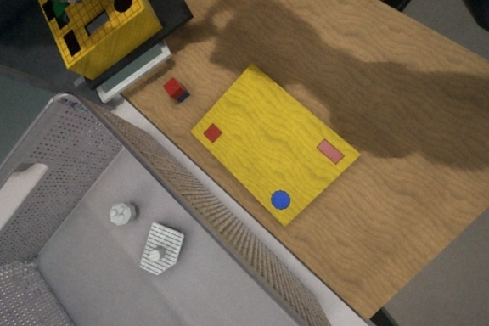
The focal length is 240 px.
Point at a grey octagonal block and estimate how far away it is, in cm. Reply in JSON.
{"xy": [128, 214], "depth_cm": 28.5}
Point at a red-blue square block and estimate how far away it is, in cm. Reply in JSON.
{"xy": [177, 88], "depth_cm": 27.9}
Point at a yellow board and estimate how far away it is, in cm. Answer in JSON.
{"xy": [250, 111], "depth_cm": 27.5}
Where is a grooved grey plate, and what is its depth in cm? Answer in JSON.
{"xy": [166, 242], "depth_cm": 28.3}
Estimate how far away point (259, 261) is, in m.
0.192
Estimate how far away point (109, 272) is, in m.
0.316
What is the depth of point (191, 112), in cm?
30.7
